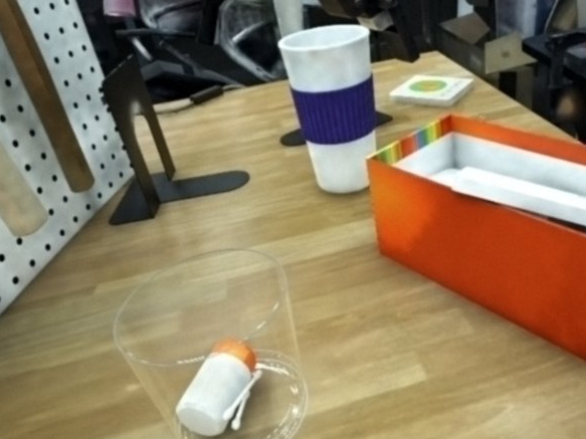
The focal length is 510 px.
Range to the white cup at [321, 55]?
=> Around 461 millimeters.
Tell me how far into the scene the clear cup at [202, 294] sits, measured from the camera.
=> It's roughly 343 millimeters from the lens.
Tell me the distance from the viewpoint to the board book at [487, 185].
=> Depth: 305 millimeters.
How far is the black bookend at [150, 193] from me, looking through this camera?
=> About 589 millimeters.
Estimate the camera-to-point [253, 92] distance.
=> Its depth is about 920 millimeters.
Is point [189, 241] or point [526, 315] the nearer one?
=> Point [526, 315] is the nearer one.
